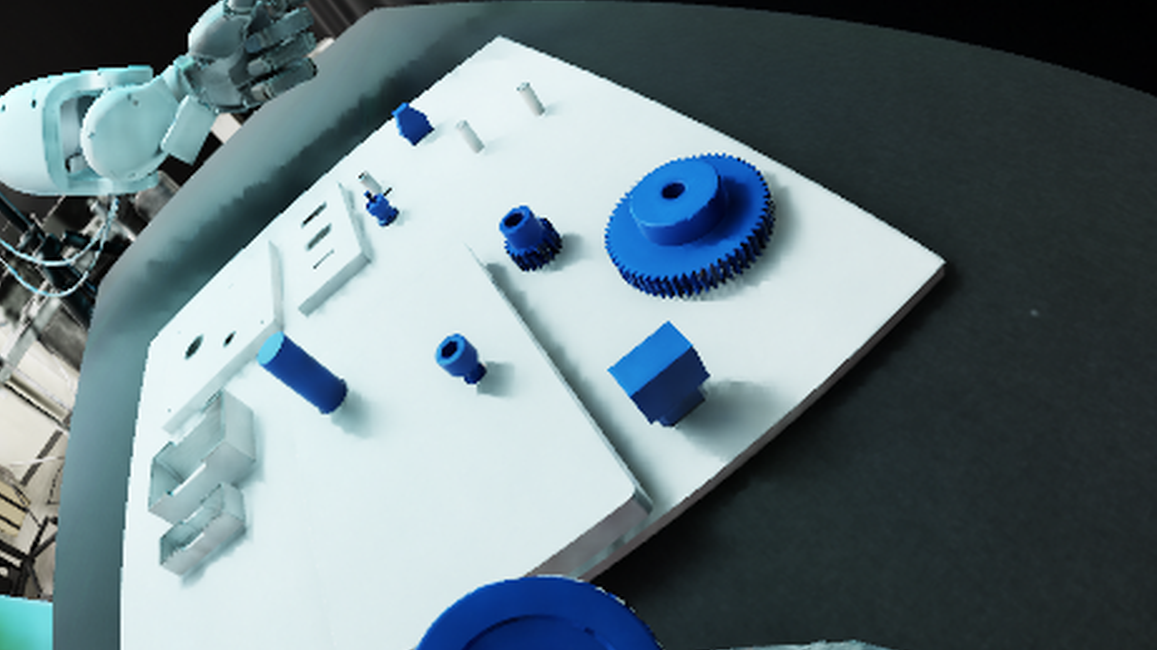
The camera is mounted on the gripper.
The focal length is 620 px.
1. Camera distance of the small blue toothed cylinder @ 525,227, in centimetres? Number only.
23.8
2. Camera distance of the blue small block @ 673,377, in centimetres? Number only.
15.9
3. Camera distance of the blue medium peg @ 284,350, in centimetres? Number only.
22.0
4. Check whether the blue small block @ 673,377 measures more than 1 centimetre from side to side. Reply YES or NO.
YES.
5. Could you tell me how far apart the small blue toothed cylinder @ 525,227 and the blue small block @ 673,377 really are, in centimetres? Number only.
10.1
